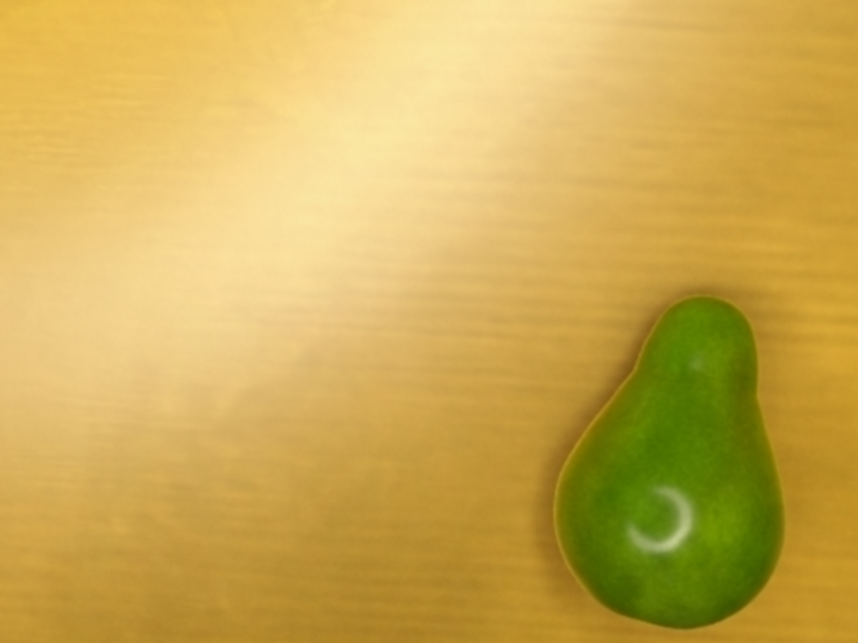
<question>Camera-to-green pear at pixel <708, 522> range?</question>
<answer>About 13.2 inches.</answer>
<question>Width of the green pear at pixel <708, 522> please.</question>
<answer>About 2.5 inches.</answer>
